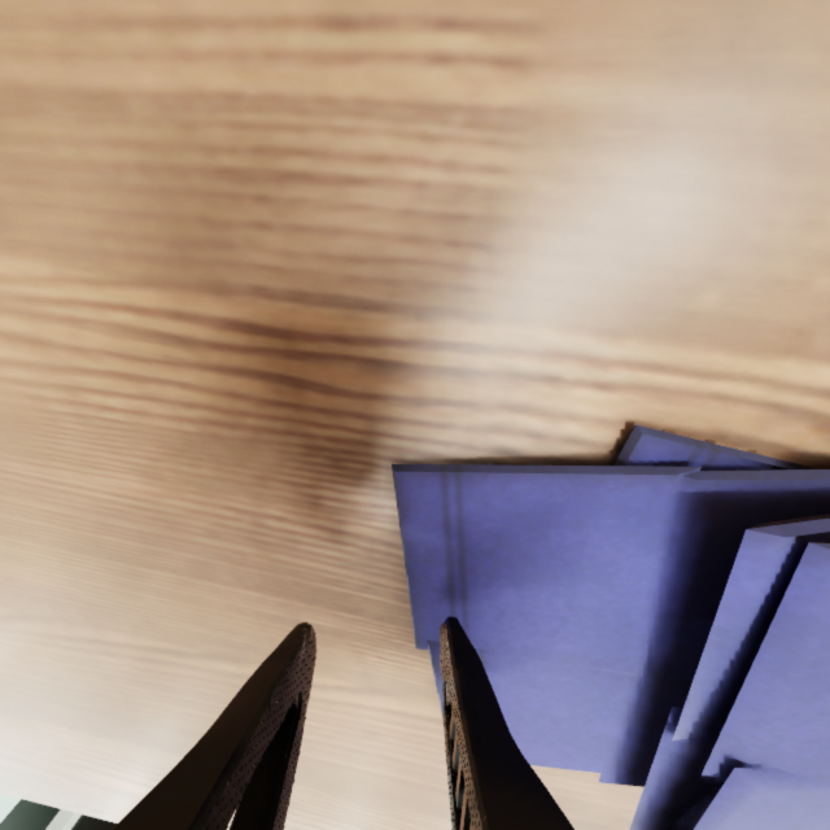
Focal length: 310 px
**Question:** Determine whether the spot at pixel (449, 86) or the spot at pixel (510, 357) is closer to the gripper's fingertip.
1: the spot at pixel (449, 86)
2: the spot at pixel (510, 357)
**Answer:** 2

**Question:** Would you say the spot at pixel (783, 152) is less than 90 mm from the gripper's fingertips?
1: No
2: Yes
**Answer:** 1

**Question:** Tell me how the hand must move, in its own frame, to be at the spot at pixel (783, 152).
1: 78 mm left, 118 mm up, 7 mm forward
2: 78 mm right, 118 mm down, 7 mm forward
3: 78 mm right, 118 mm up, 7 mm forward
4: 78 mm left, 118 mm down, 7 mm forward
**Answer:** 3

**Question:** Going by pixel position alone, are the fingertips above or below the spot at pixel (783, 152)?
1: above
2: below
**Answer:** 2

